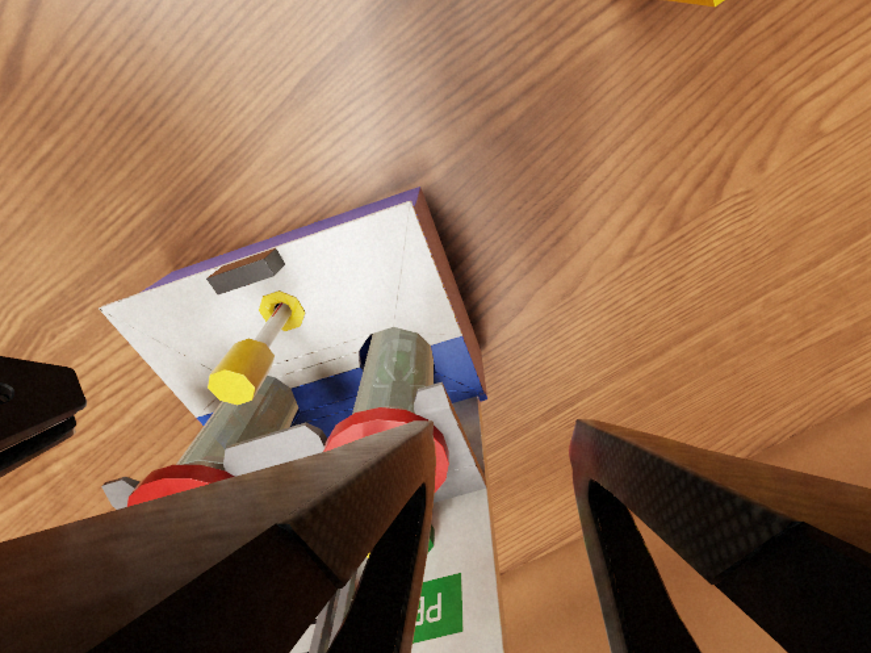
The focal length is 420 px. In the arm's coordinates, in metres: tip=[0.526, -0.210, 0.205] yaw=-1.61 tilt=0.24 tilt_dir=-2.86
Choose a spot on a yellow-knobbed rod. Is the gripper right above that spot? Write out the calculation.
Yellow-knobbed rod: pixel (226, 381)
Where the gripper would land: (464, 217)
Offset right in the image ≈ -0.101 m
Offset up in the image ≈ -0.031 m
Image right, in the arm's axes = (cos(yaw), sin(yaw)) = (cos(-1.61), sin(-1.61)) = (-0.039, -0.999)
Image up, in the arm's axes = (-sin(yaw), cos(yaw)) = (0.999, -0.039)
Move = offset right × image right + offset up × image up = -0.101 × (-0.039, -0.999) + (-0.031) × (0.999, -0.039) = (-0.027, 0.102) m
New position = tip + move = (0.526, -0.210) + (-0.027, 0.102) = (0.499, -0.108) m
Length of the move = √((-0.027)² + 0.102²) = 0.106 m
Lined up (within 0.02 m)? 0.106 ≥ 0.02, so no
